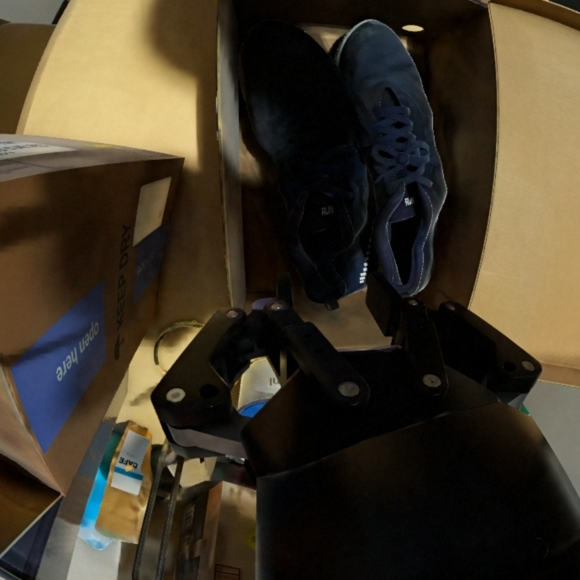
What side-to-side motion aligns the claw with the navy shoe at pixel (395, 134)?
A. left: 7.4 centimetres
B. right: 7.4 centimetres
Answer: B.
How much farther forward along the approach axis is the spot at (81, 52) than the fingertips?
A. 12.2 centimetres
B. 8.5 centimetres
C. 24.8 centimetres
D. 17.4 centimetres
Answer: D.
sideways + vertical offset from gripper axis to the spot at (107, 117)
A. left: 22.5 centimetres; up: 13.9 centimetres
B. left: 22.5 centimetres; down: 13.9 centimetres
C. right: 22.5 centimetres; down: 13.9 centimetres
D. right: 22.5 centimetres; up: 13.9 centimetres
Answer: A.
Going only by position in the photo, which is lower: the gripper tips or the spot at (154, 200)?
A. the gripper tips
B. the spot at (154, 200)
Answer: A.
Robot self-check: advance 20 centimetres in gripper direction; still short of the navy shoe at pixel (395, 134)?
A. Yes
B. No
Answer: B.
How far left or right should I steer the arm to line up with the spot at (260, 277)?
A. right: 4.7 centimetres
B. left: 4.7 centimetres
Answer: B.
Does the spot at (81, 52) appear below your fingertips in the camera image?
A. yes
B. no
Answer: B.
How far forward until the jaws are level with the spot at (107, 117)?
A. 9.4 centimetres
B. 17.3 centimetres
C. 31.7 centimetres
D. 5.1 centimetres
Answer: B.
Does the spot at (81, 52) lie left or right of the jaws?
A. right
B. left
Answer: B.
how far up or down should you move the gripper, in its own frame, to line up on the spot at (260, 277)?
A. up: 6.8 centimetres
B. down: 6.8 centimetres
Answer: B.
